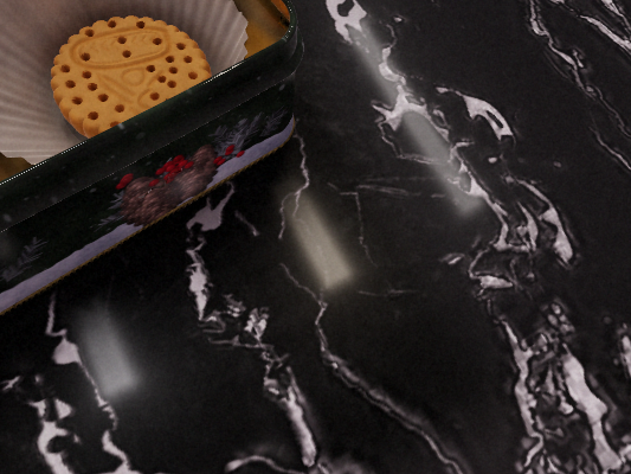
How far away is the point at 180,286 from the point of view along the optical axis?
0.575 feet

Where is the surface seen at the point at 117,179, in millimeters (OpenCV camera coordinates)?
(-51, -16, 146)

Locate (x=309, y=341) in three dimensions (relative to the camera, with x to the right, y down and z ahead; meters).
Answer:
(0.000, 0.033, 0.171)

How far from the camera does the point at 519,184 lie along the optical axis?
0.196 m

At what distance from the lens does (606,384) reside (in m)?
0.171

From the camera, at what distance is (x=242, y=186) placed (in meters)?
0.188

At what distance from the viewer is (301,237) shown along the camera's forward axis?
18.3cm

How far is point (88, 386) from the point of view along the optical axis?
164mm

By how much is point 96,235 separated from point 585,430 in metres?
0.167

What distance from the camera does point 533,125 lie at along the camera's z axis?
0.206 m

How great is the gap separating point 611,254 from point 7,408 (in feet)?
0.671

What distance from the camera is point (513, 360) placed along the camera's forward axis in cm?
17.2

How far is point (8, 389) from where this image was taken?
16.3cm

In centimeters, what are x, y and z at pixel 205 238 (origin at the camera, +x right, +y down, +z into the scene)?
(-3.5, 0.0, 18.1)
